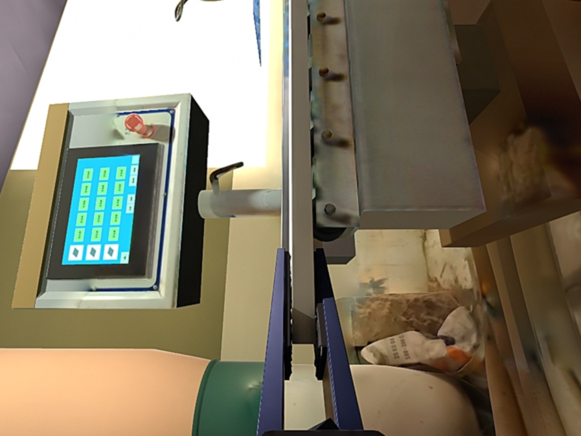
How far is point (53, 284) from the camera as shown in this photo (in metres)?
0.545

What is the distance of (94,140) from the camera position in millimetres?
606

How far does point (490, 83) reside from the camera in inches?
18.38

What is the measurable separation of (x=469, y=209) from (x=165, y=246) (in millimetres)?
513

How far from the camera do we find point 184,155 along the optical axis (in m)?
0.569

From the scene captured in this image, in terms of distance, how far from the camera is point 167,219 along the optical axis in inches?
21.69

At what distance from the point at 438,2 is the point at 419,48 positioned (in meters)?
0.046

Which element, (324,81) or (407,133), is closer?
(407,133)

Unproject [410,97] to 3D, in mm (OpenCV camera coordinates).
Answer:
(75, -76, 180)

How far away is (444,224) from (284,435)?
0.569ft

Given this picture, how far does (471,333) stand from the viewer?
135.9 centimetres

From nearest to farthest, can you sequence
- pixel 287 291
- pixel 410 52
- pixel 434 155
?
1. pixel 287 291
2. pixel 434 155
3. pixel 410 52

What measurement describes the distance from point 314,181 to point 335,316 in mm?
89

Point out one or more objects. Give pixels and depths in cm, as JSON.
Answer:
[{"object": "blue perforated guard plate", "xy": [257, 19], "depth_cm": 38.9}, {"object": "white panel", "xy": [301, 156], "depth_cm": 13.4}, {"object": "printed sack", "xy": [465, 341], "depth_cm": 135.7}, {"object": "control panel", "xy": [168, 131], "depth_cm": 59.3}]

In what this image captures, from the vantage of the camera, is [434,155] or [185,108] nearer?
[434,155]

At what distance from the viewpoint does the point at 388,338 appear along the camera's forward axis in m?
1.564

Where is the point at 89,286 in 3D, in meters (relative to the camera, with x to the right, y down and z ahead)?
(-0.386, 0.130, 0.537)

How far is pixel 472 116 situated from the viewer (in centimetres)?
52.0
